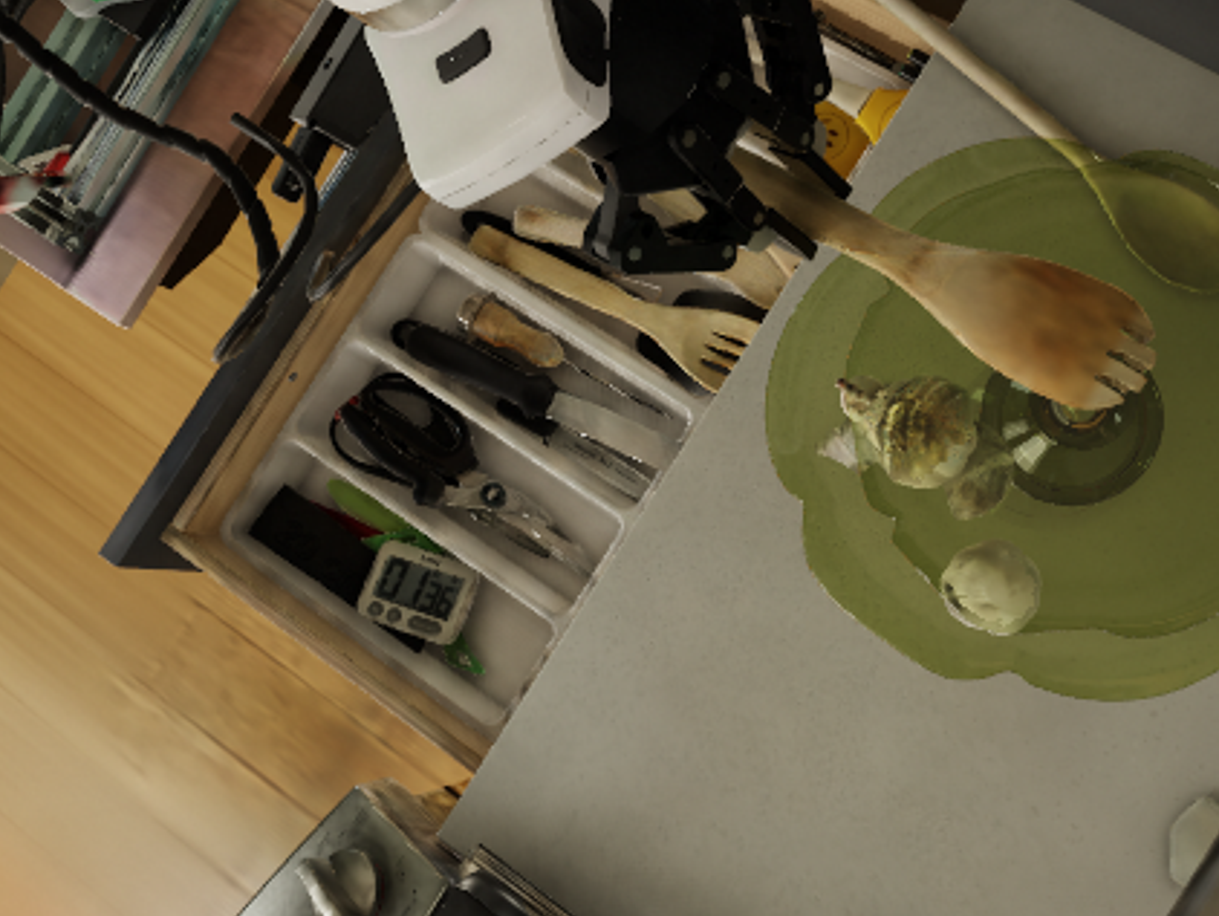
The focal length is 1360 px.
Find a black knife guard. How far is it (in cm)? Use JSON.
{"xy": [313, 544], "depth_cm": 106.5}
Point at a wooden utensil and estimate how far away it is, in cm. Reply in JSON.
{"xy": [1061, 325], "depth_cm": 54.2}
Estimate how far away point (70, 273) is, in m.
1.18
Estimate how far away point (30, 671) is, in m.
1.96
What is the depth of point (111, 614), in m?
1.95
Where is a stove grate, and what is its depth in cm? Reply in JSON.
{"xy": [480, 914], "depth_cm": 81.6}
